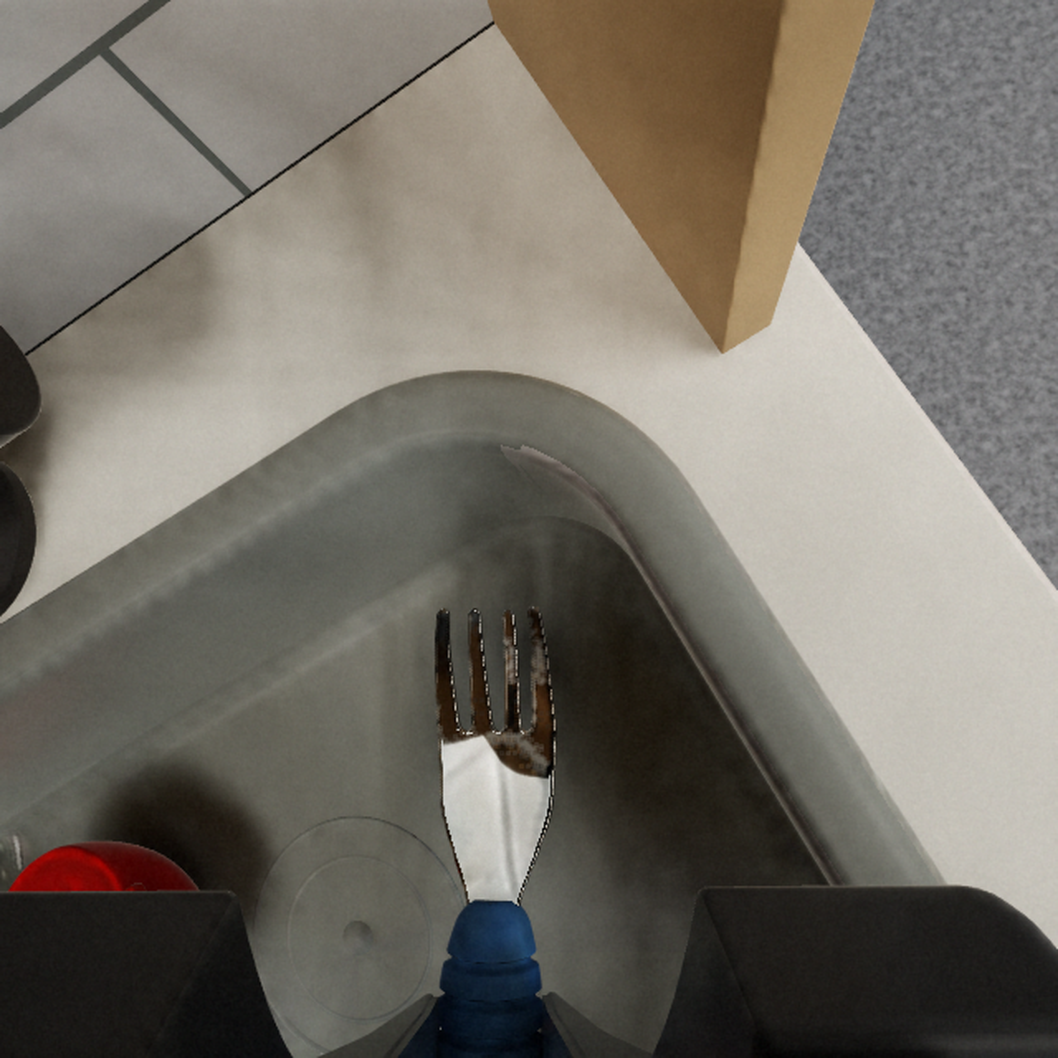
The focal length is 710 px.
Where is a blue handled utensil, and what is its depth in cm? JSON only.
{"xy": [501, 984], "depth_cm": 12.8}
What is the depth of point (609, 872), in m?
0.167
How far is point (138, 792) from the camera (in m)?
0.195
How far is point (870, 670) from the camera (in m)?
0.103
